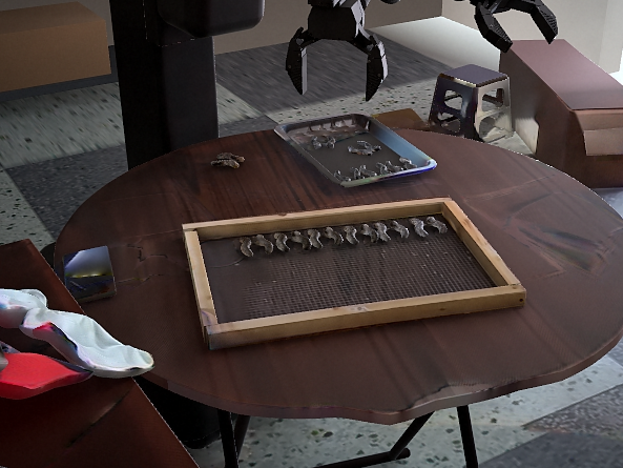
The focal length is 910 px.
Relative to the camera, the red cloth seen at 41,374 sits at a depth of 3.1ft.
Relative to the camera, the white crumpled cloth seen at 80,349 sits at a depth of 3.2ft.
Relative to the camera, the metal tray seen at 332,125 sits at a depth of 5.9ft.
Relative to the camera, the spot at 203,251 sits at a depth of 4.4ft.
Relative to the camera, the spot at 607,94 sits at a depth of 10.5ft.
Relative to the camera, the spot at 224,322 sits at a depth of 3.9ft.
